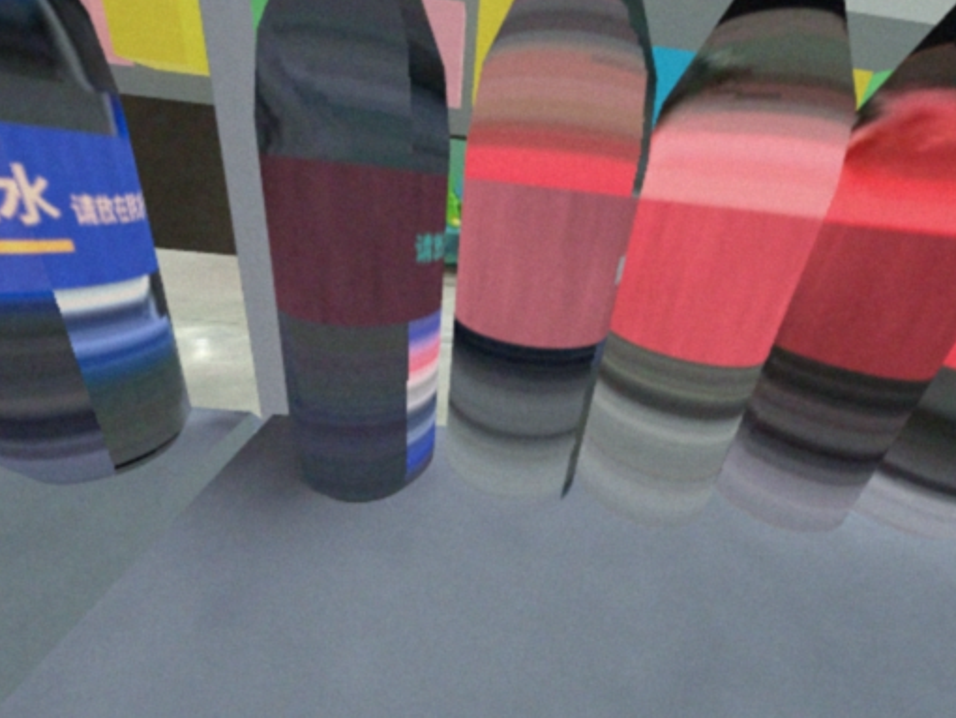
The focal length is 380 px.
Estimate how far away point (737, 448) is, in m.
0.264
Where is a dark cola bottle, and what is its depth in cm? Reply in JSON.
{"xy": [366, 72], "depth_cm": 15.4}
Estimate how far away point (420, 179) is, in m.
0.181
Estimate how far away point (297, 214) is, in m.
0.172
